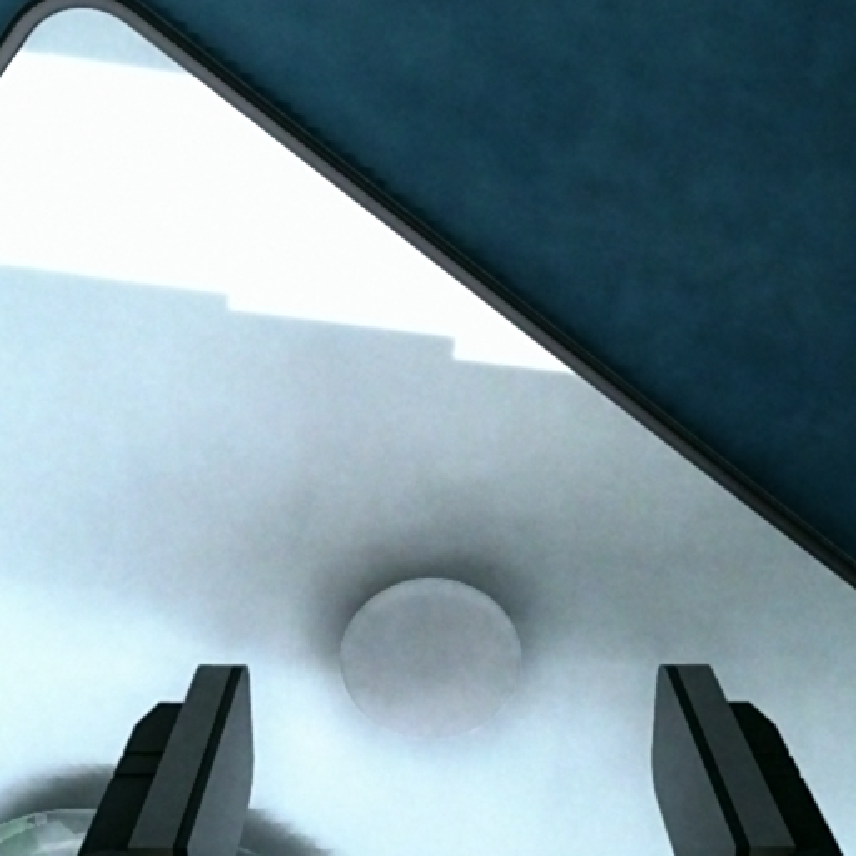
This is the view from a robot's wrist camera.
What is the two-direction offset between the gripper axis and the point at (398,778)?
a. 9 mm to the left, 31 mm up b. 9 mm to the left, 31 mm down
b
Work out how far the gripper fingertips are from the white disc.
14 mm.
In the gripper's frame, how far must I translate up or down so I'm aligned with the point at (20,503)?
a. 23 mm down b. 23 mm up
b
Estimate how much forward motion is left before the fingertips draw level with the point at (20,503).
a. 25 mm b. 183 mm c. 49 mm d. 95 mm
a
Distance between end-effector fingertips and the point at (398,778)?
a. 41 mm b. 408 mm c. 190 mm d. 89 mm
a
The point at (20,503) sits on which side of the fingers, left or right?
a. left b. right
a
